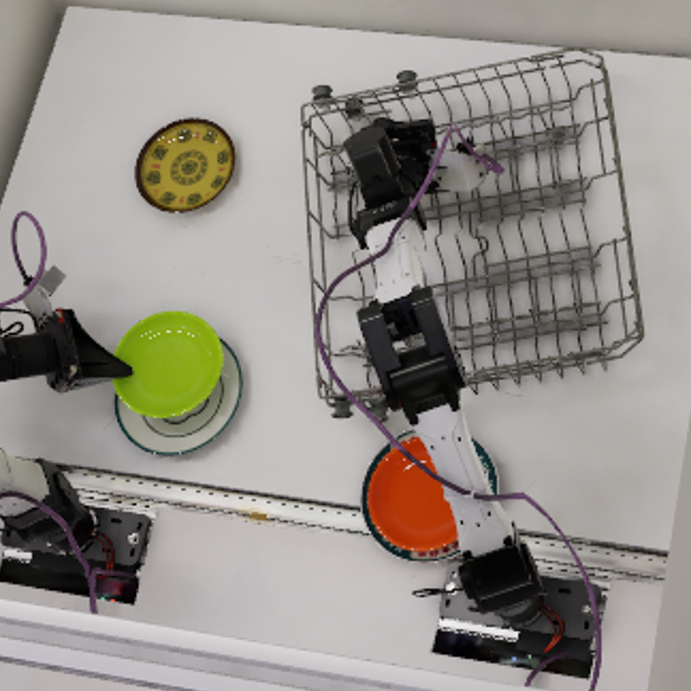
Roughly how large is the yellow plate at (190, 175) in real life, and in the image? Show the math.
True size: about 15.1 cm
Opposite edges: (147, 202), (221, 128)
Apparent size = sqrt((221 - 147)^2 + (202 - 128)^2) = 105 px
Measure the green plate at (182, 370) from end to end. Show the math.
True size: about 15.0 cm
Opposite edges: (168, 311), (168, 418)
Apparent size = 418 - 311 = 107 px
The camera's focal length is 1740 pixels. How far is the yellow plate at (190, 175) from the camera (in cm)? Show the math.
Distance from the camera = focal length * true size / apparent size = 1740 * 15.1 / 105 = 250.2 cm
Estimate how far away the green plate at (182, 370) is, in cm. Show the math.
Distance from the camera = focal length * true size / apparent size = 1740 * 15.0 / 107 = 243.9 cm
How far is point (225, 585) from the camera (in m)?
2.258
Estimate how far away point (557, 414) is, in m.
2.287
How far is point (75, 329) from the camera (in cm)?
233.2
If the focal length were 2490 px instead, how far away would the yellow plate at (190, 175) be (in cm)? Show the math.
Distance from the camera = focal length * true size / apparent size = 2490 * 15.1 / 105 = 358.1 cm
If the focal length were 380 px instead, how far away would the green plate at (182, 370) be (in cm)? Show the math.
Distance from the camera = focal length * true size / apparent size = 380 * 15.0 / 107 = 53.3 cm
